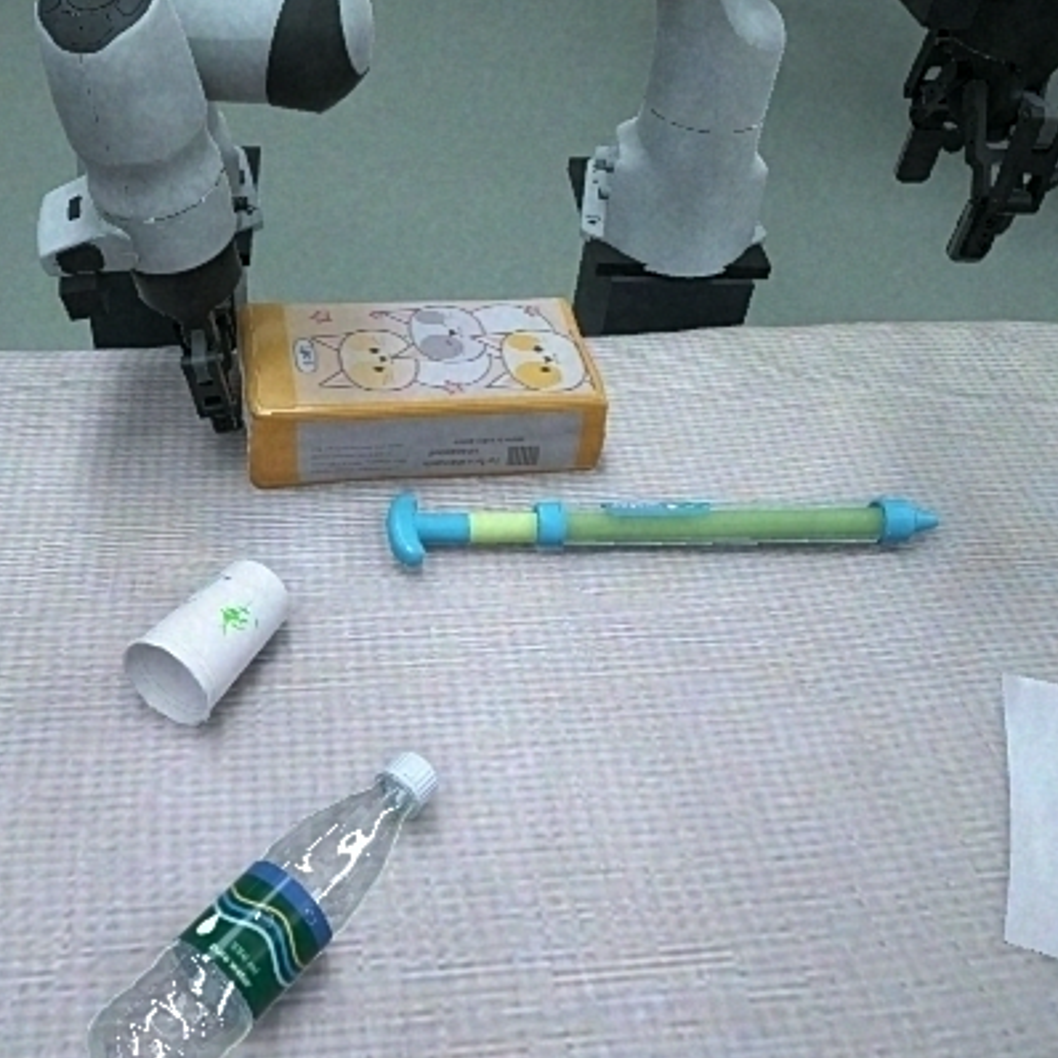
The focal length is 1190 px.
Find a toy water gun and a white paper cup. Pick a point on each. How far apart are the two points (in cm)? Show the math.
Toy water gun: pixel (844, 514), depth ~ 88.6 cm
White paper cup: pixel (200, 631), depth ~ 73.5 cm
Gap across the image ~ 45.6 cm
Depth gap = 88.6 - 73.5 = 15.1 cm
Distance = sqrt(gap across the image**2 + depth gap**2) = sqrt(45.6**2 + 15.1**2) = 48.0 cm
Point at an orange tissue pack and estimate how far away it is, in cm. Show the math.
Location: (429, 373)
Opposite edges: (241, 396), (603, 389)
Size in pixels = sqrt((603 - 241)**2 + (396 - 389)**2) = 362 px
True size ~ 27.2 cm
Distance from the camera = focal length * true size / size in pixels = 1190 * 27.2 / 362 = 89.4 cm
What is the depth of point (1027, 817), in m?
0.739
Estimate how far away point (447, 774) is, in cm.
74.3
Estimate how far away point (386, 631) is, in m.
0.821
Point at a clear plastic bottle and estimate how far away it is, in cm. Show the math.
Location: (176, 1054)
Opposite edges: (218, 898), (297, 978)
Size in pixels = sqrt((297 - 218)**2 + (978 - 898)**2) = 112 px
True size ~ 5.7 cm
Distance from the camera = focal length * true size / size in pixels = 1190 * 5.7 / 112 = 60.6 cm
